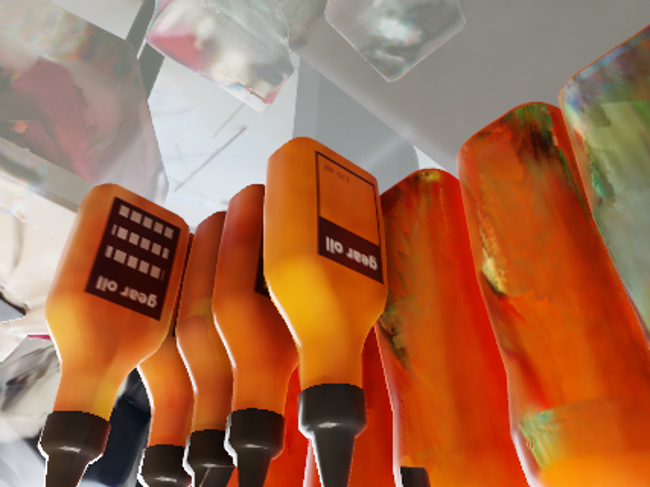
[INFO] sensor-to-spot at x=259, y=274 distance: 28 cm
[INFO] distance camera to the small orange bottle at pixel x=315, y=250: 25 cm
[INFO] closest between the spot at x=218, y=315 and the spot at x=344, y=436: the spot at x=344, y=436
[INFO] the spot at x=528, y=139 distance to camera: 25 cm
